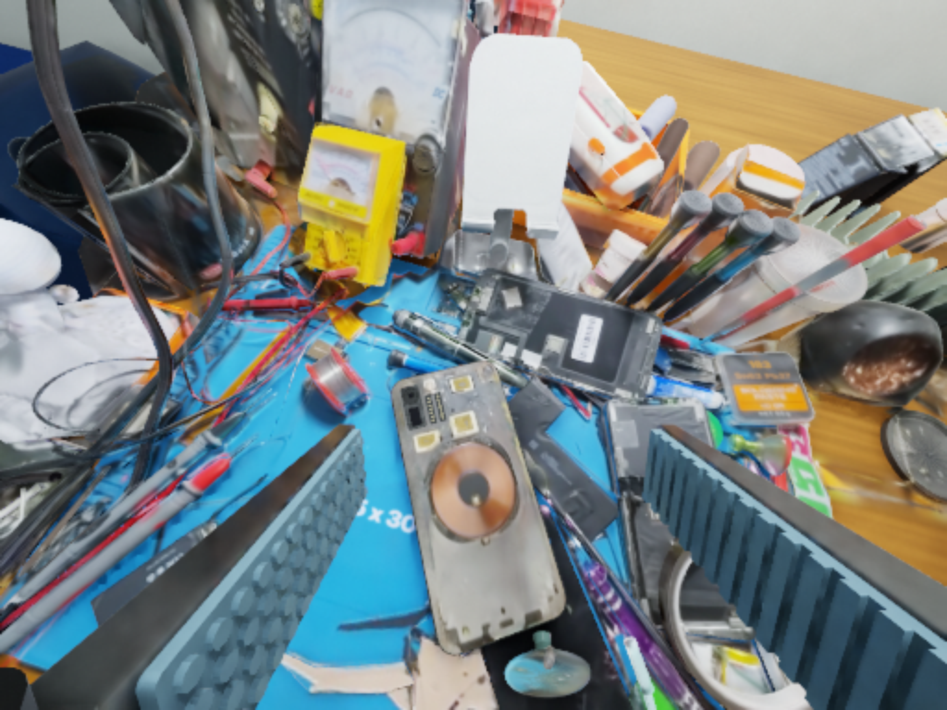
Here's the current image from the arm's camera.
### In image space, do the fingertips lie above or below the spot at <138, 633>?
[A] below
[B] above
[B] above

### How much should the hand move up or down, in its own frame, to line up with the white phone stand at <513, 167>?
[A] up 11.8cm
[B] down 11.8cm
[A] up 11.8cm

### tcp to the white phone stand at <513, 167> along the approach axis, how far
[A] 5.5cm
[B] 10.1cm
[B] 10.1cm

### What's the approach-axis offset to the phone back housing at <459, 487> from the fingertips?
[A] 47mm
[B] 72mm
[B] 72mm

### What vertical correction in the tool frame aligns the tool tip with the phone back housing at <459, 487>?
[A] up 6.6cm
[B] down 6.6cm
[B] down 6.6cm

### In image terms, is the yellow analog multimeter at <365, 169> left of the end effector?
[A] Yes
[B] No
[A] Yes

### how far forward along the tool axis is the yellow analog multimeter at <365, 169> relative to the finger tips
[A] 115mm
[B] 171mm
[A] 115mm

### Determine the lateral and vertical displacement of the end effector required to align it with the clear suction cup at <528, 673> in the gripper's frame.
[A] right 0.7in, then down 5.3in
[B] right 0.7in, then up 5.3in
[A] right 0.7in, then down 5.3in

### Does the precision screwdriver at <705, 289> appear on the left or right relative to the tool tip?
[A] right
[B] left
[A] right

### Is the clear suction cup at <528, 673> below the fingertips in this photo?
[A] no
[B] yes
[B] yes

